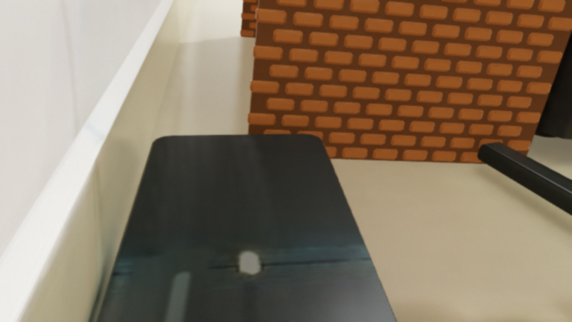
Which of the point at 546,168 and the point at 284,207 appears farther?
the point at 546,168

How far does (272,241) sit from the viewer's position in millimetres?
397

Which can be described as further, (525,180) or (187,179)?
(525,180)

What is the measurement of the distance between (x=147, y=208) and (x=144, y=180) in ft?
0.171

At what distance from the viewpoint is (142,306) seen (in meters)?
0.326

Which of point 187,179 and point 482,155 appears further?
point 482,155

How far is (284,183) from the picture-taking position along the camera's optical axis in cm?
48.1

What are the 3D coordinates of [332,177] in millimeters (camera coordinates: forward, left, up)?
(498, -47, -16)

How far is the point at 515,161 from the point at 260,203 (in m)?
0.338

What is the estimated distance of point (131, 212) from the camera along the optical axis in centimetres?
42.7

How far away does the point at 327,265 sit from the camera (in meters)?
0.374

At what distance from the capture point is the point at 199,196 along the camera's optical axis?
453 mm

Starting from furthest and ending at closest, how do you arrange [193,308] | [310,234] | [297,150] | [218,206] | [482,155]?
[482,155] > [297,150] > [218,206] > [310,234] > [193,308]

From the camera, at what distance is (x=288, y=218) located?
0.427m

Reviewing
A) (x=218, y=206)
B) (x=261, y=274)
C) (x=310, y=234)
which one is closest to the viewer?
(x=261, y=274)

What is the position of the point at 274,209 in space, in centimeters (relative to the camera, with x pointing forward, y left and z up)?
(43.9, 1.0, -4.3)

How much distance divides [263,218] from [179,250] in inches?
3.15

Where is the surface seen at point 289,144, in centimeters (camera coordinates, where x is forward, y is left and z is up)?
(56.1, -0.4, 1.8)

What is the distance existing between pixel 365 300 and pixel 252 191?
165 millimetres

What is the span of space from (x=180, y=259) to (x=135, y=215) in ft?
0.247

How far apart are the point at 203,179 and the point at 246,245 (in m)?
0.115

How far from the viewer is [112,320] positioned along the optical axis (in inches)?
12.37

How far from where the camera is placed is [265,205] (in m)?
0.444
